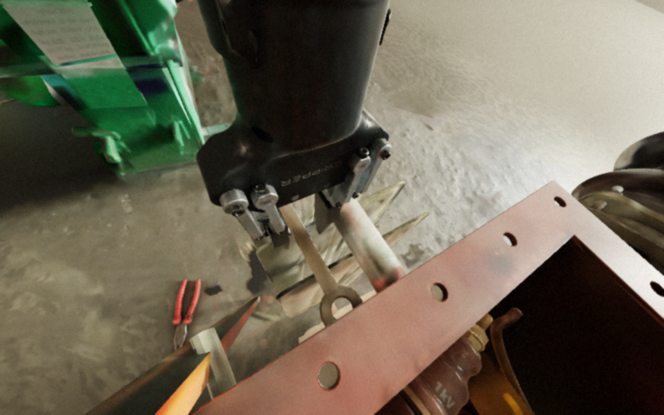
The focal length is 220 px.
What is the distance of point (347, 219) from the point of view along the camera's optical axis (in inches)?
8.44

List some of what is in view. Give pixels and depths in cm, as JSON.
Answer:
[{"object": "red handled pliers", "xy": [181, 328], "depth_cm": 63.8}, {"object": "spanner", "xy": [295, 225], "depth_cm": 21.1}]

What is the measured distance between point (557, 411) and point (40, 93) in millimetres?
1753

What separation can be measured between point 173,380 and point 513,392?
0.853 feet

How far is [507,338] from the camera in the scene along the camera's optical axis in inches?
10.39

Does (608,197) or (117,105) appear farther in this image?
(117,105)

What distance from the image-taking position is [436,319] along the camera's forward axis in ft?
0.410

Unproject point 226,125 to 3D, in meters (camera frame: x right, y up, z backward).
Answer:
(-0.426, 0.332, -0.895)

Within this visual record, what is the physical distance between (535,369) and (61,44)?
0.822 m

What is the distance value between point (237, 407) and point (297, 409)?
0.084 feet

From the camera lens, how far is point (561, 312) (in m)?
0.202

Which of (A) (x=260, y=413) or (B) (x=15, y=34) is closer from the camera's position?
(A) (x=260, y=413)

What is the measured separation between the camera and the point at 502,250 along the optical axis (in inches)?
6.13

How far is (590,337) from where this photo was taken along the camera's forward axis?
0.624 ft

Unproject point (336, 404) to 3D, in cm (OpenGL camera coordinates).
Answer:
(0.2, -8.9, -10.0)

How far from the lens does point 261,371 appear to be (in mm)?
101

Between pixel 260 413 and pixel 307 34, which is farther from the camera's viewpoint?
pixel 260 413

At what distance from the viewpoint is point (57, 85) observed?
0.477m
